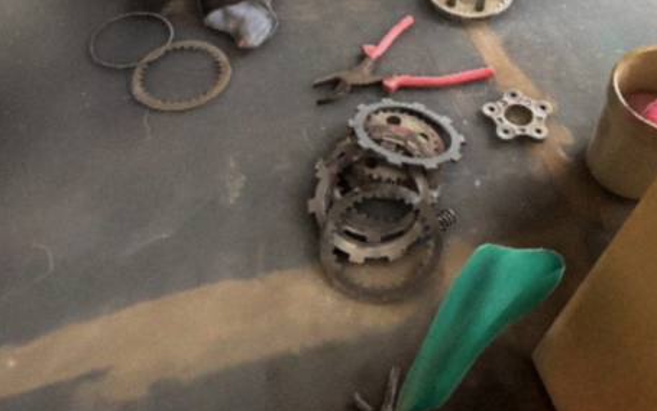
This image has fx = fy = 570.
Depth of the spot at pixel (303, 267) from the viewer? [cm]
Estimated at 52.0 cm.
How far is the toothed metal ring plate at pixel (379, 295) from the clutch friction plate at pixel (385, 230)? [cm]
Approximately 6.4 cm.
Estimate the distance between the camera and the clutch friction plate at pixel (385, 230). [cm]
Roughly 52.7 cm.
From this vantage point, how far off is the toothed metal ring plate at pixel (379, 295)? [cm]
Approximately 49.5 cm.
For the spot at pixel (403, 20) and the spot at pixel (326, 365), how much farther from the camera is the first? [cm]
That's about 21.0 cm.
